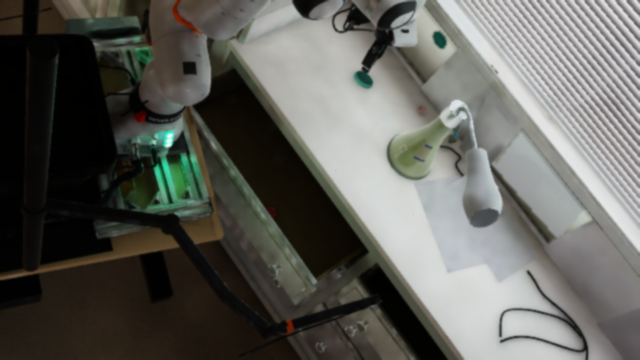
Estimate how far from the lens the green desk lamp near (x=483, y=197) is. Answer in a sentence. It's about 5.1 ft away.
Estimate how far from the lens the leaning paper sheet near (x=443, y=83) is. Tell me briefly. Somewhere near 6.6 ft.
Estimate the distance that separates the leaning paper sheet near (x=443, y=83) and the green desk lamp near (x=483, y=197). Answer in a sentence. It comes to 1.8 ft.
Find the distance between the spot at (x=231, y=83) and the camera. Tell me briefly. Somewhere near 6.8 ft.
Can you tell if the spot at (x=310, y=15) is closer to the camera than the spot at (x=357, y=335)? yep
